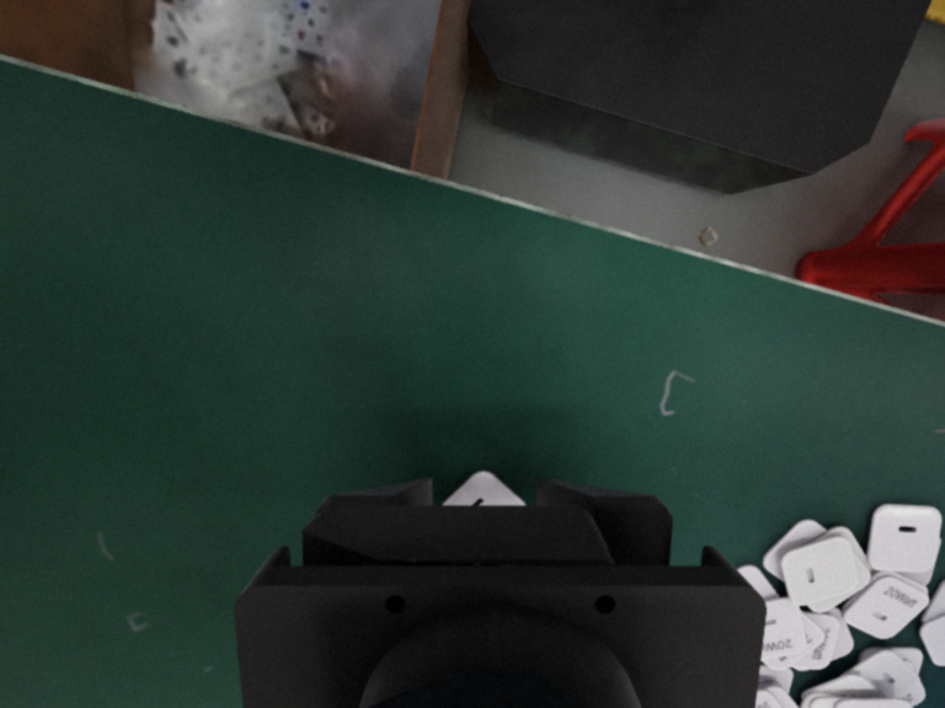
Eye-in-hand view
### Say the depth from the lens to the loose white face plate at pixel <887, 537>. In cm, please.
Roughly 19.4cm.

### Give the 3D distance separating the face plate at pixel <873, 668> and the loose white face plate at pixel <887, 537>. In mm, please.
Around 71mm.

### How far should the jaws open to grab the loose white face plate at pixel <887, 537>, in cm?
My estimate is 3.2cm.

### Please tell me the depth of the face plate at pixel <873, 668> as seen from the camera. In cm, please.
Somewhere near 20.8cm.

